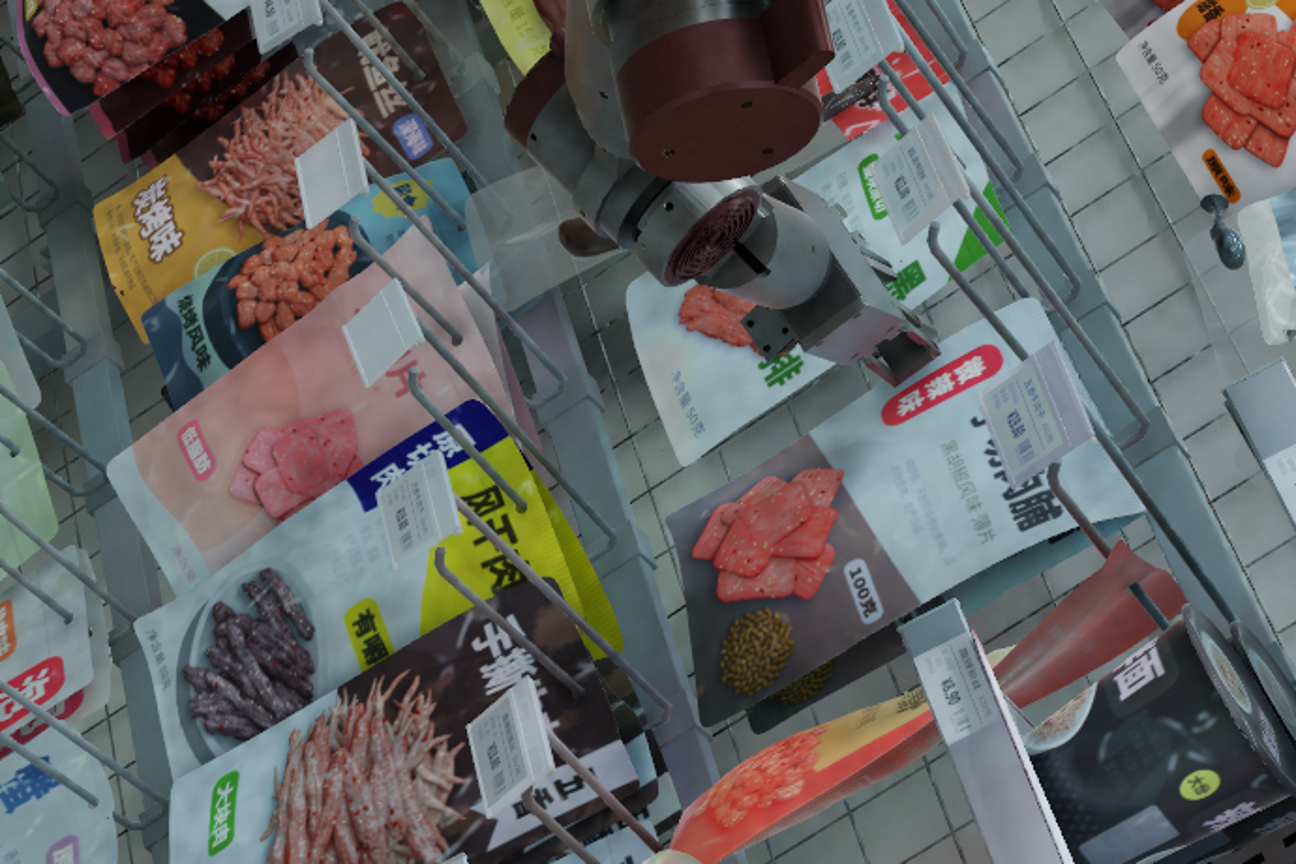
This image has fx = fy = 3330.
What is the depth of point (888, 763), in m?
1.535
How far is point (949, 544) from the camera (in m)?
1.700
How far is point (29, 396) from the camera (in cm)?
220.3
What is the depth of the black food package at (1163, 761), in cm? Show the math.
True size ≈ 8.1 cm
Edges: (1121, 663), (1198, 839)
Size in the image = √((1198 - 1121)² + (839 - 663)²) = 192 px
Distance = focal length × true size / size in the image = 3330 × 8.1 / 192 = 140.5 cm
